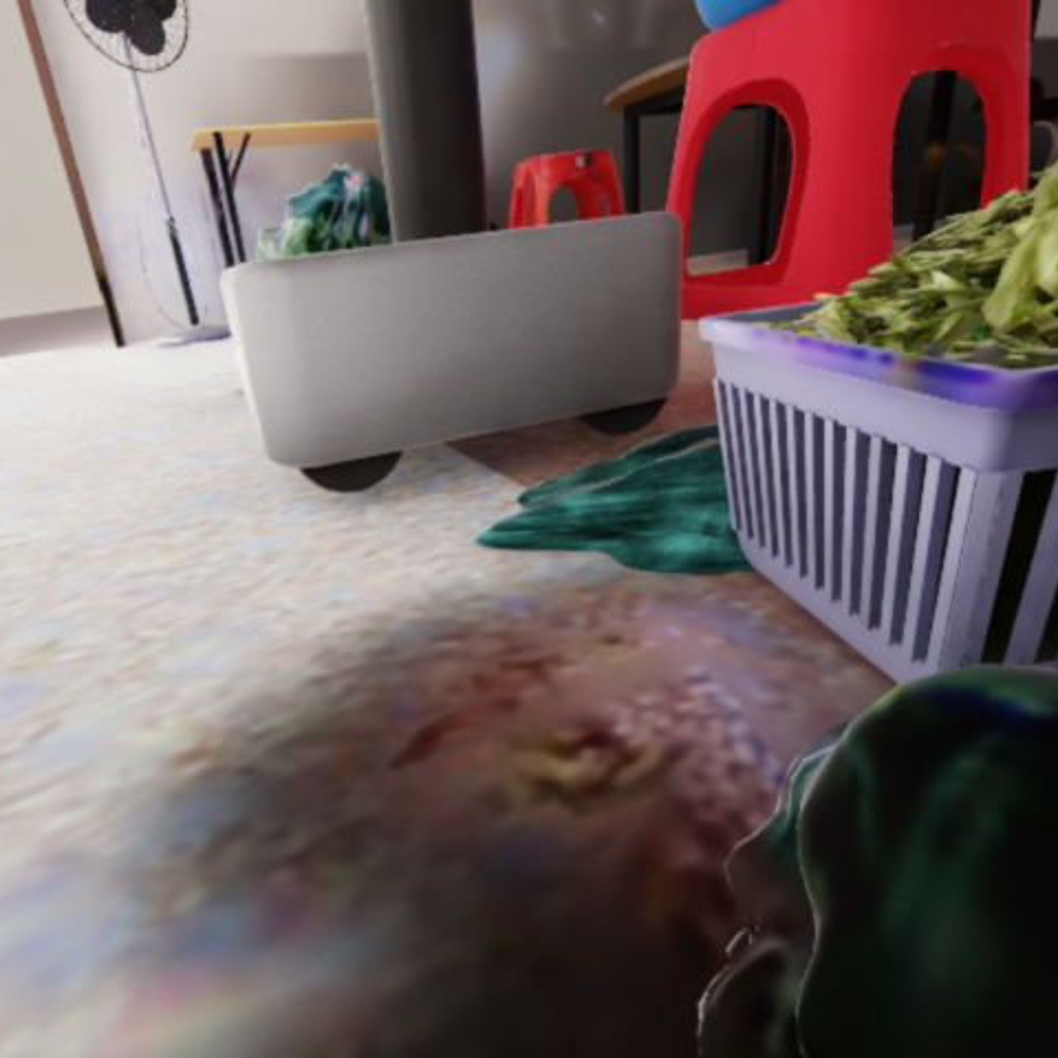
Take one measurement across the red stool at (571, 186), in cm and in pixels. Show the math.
Actual size ≈ 36.2 cm
Endpoints: (511, 194), (619, 181)
Size in the image = sqrt((619 - 511)^2 + (194 - 181)^2) = 109 px
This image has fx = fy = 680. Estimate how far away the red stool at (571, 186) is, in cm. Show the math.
Depth = focal length * actual size / size in the image = 680 * 36.2 / 109 = 225.8 cm
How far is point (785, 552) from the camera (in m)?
0.459
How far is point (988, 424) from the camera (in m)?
0.274
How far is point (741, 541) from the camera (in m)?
0.526
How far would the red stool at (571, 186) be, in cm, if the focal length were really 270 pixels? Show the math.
Depth = focal length * actual size / size in the image = 270 * 36.2 / 109 = 89.7 cm
